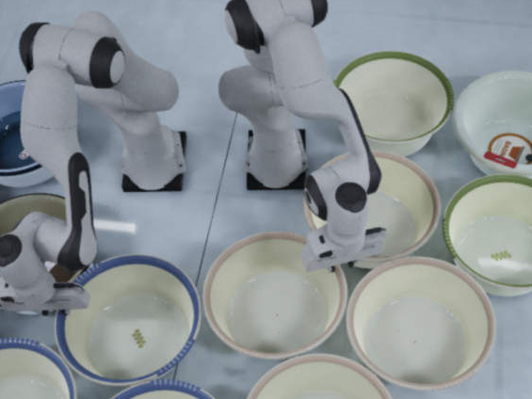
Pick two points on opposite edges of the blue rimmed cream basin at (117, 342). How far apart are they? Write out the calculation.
True size ≈ 36.1 cm
Edge pixels: (54, 319), (201, 319)
Size in the image = 201 - 54 = 147 px
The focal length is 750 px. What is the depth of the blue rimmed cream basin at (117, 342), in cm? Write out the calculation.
Distance from the camera = focal length × true size / size in the image = 750 × 36.1 / 147 = 184.2 cm
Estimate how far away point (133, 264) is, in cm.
191.9
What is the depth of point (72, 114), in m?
1.52
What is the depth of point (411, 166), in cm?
202.5
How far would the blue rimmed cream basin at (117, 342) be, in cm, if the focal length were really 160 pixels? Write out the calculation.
Distance from the camera = focal length × true size / size in the image = 160 × 36.1 / 147 = 39.3 cm
